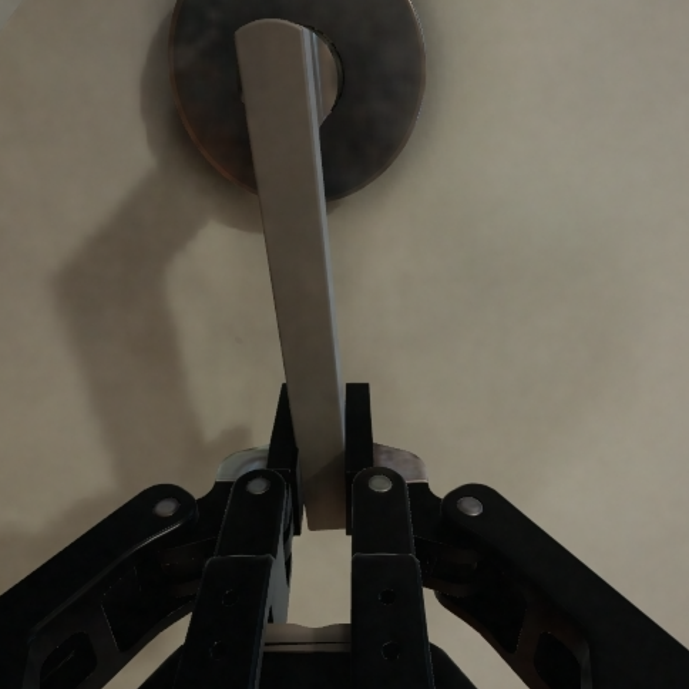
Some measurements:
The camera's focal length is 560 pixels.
camera to the surface at (107, 26) distance pls
(Unit: millimetres) Leave out the unit.
148

How much farther than the surface at (551, 178) is the surface at (638, 456) from the camera (millimetres)? Leave out the unit.
53

how far away is the surface at (419, 496) from the camera in this shot
(Unit: millimetres) Leave out the unit.
123

Which one is deeper in the image, the surface at (400, 241) or the surface at (309, 383)?
surface at (400, 241)

depth from camera for the surface at (83, 202)
(Unit: millimetres) Leave out the unit.
170

